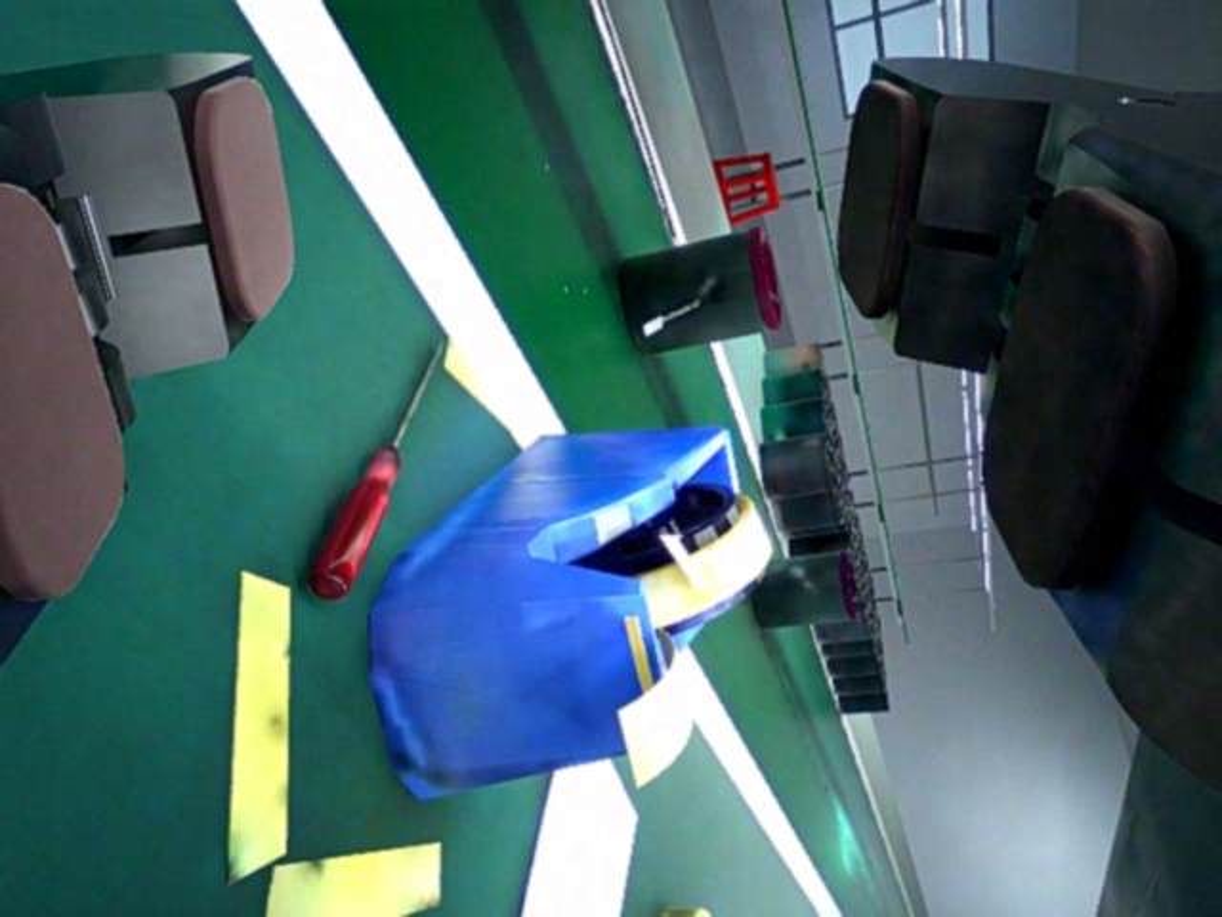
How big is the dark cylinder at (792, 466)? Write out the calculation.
Actual span ≈ 8.9 cm
Edge pixels: (760, 471), (830, 461)
Span in pixels = √((830 - 760)² + (471 - 461)²) = 71 px
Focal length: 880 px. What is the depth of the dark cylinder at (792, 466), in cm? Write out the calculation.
Distance = focal length × actual span / span in pixels = 880 × 8.9 / 71 = 110.3 cm
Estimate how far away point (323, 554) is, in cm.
24.9
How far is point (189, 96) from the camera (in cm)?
10.6
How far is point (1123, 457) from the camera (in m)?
0.061
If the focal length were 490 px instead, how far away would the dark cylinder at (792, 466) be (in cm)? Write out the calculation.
Distance = focal length × actual span / span in pixels = 490 × 8.9 / 71 = 61.4 cm
